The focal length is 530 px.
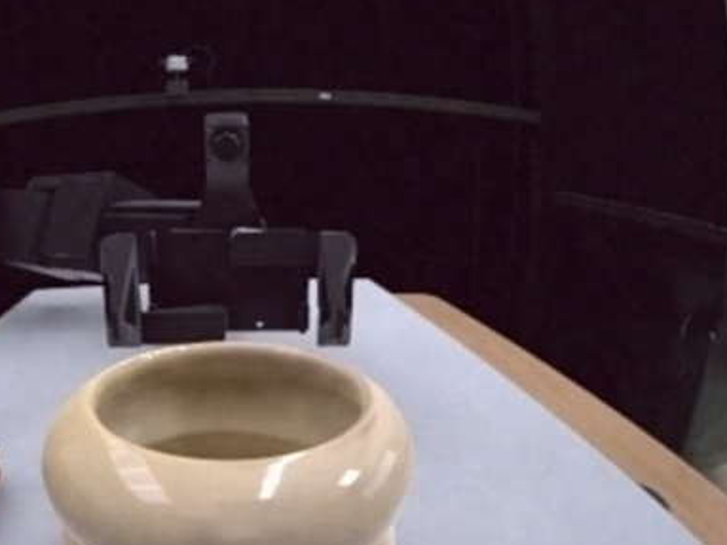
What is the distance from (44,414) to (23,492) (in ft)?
0.32

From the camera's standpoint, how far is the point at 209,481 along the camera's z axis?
3.71 inches

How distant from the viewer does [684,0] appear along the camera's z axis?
1.27 m

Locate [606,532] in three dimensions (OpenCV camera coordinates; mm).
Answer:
(133, 123, 231)

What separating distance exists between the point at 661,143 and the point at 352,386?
1597mm

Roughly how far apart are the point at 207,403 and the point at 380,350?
31.3 cm

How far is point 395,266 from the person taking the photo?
5.738ft

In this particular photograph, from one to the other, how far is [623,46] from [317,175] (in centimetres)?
107.4

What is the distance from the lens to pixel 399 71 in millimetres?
1623

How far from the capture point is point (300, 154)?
1.65 metres

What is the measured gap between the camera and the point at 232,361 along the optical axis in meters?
0.17

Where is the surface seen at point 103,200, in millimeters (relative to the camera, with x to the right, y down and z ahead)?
(-248, -77, 466)

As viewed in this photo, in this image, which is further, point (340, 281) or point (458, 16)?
point (458, 16)

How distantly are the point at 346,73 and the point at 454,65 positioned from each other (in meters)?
0.35

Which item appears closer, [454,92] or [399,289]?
[454,92]

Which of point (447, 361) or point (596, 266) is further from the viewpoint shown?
point (596, 266)

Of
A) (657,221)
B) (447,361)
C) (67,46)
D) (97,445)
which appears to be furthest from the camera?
(67,46)

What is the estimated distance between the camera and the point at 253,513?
92 mm

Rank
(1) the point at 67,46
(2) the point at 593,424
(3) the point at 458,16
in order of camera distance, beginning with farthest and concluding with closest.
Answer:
(3) the point at 458,16, (1) the point at 67,46, (2) the point at 593,424

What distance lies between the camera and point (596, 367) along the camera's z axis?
1602 millimetres

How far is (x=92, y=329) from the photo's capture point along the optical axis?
48.9 centimetres

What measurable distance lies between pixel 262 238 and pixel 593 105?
5.109 feet

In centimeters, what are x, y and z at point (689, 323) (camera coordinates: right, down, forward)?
(101.9, 10.7, 142.3)
